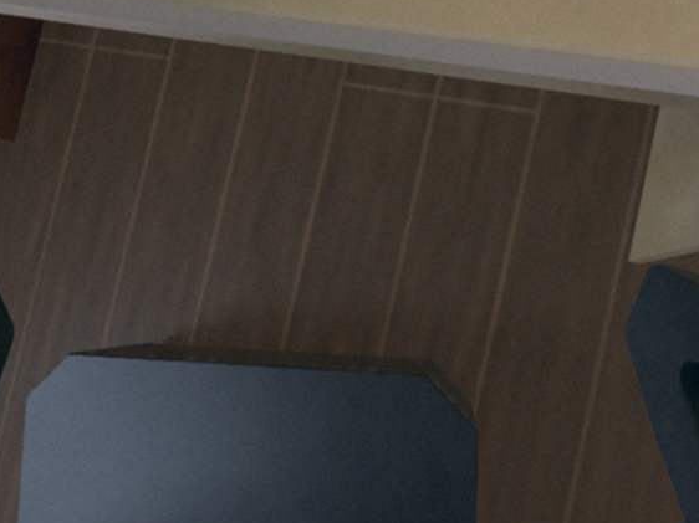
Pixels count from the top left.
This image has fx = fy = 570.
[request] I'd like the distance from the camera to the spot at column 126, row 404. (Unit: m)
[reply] 0.747 metres
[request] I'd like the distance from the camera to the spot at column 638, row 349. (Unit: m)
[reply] 0.090 metres
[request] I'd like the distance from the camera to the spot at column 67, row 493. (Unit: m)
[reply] 0.752 metres
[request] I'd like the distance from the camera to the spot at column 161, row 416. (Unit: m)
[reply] 0.738 metres
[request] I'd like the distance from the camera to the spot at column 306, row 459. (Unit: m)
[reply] 0.703 metres
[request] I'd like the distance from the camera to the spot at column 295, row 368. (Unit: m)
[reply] 0.714 metres
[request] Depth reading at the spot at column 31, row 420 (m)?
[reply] 0.769 metres
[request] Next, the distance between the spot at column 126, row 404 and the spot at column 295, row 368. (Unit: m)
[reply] 0.237 metres
